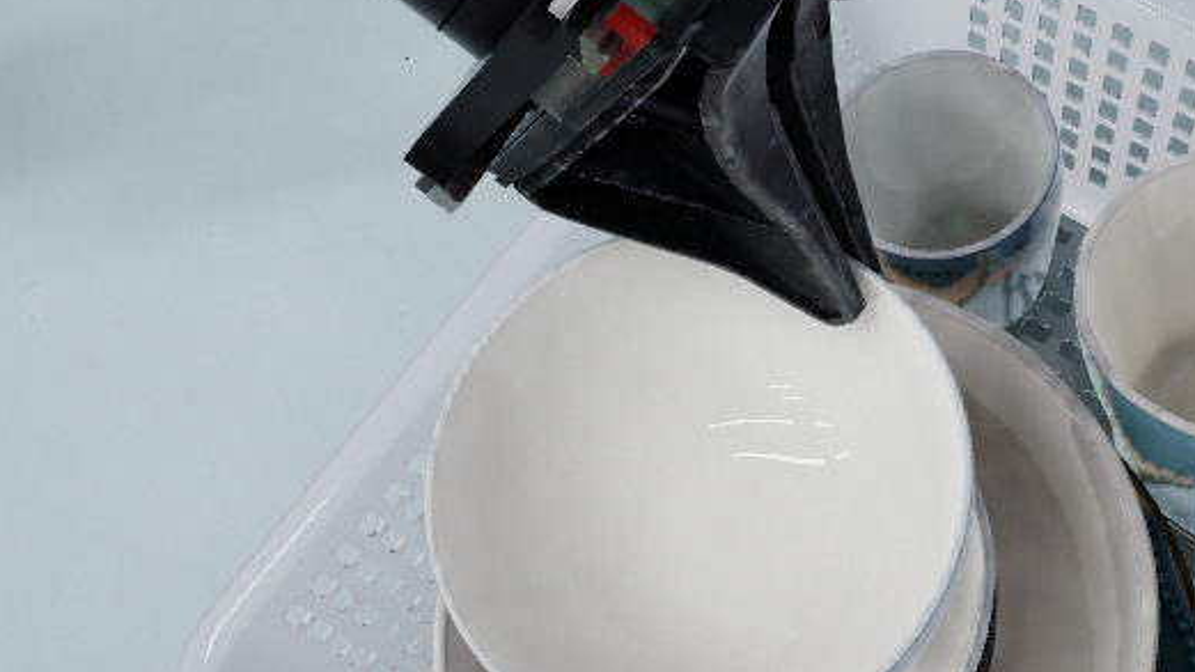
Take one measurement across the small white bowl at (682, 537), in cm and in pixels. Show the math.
Actual span ≈ 12.0 cm
Edge pixels: (424, 483), (972, 526)
Span in pixels = √((972 - 424)² + (526 - 483)²) = 550 px
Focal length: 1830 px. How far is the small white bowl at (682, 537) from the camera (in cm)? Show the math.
Depth = focal length × actual span / span in pixels = 1830 × 12.0 / 550 = 39.9 cm
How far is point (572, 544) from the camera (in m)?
0.439
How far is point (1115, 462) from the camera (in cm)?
45.8
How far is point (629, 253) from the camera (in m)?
0.425
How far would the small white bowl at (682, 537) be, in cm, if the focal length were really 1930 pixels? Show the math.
Depth = focal length × actual span / span in pixels = 1930 × 12.0 / 550 = 42.1 cm
